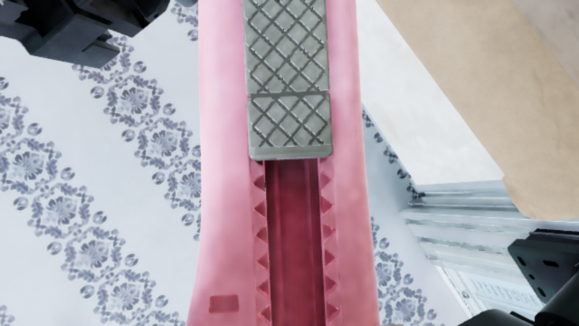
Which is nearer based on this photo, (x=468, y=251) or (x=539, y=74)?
(x=539, y=74)

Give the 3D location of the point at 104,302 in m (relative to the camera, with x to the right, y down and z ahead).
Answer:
(-0.207, 0.156, 0.562)

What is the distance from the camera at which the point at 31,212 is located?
1.793 ft

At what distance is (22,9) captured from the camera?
126 millimetres

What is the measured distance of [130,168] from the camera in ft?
1.903

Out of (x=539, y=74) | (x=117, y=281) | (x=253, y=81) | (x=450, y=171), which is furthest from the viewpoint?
(x=117, y=281)

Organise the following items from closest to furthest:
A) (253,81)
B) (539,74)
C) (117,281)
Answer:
(253,81) → (539,74) → (117,281)

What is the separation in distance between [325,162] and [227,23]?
1.13 inches

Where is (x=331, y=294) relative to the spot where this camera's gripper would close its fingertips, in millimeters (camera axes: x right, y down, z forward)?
(8, -12, -11)

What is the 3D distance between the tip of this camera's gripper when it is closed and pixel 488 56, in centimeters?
9.3

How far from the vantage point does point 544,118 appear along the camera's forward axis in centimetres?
13.2

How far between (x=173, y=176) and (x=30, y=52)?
463 millimetres

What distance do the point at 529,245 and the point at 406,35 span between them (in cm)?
34.1

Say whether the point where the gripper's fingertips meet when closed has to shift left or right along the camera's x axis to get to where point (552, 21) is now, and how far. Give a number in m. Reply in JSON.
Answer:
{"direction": "right", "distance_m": 0.060}

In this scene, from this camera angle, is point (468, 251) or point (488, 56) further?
point (468, 251)

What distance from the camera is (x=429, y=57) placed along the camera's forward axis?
15.6 cm

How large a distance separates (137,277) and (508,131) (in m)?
0.509

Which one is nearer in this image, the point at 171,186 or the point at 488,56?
the point at 488,56

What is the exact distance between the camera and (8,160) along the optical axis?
21.38 inches

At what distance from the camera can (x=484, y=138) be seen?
6.20 inches

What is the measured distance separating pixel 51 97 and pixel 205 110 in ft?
1.775

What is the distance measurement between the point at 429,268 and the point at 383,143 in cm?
18.2

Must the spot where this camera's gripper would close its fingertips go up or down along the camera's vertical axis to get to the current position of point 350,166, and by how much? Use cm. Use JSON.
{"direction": "up", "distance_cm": 3.4}

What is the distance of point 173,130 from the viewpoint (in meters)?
0.597

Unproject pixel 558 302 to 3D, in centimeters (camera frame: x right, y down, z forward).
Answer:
(19.0, 9.8, 35.5)

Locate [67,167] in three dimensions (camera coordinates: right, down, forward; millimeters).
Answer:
(-247, 5, 560)

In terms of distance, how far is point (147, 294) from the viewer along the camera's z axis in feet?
1.891
